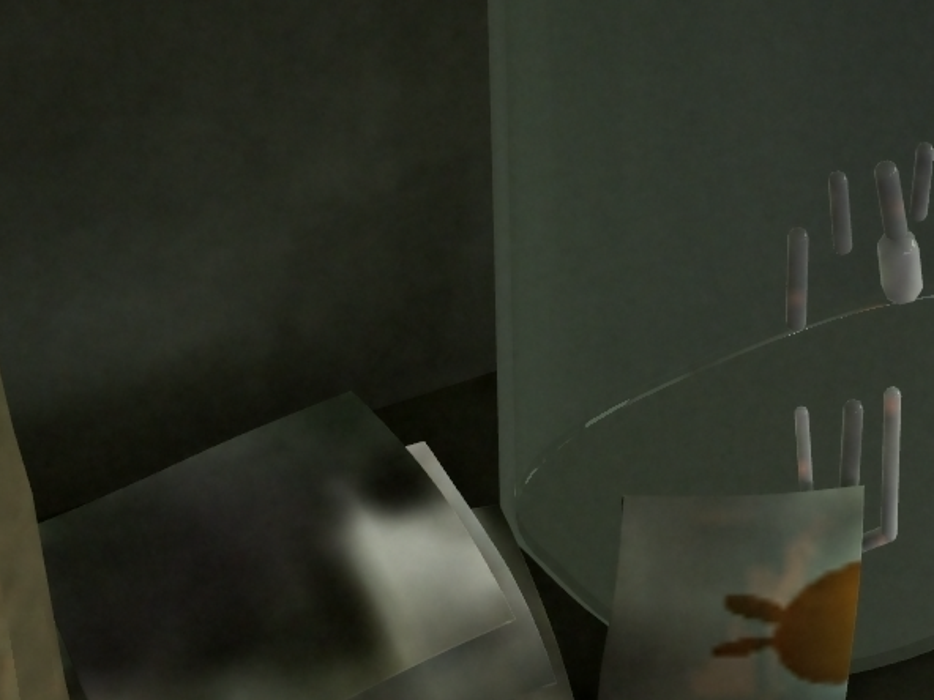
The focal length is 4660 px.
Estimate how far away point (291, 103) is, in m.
0.647
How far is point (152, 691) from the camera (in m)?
0.623
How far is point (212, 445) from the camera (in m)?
0.684
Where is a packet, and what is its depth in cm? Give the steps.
Position in the image: (724, 664)
Edges: (609, 625), (853, 632)
Size in the image = √((853 - 609)² + (632 - 625)²) = 244 px
Actual size ≈ 3.3 cm
Depth = focal length × actual size / size in the image = 4660 × 3.3 / 244 = 63.0 cm
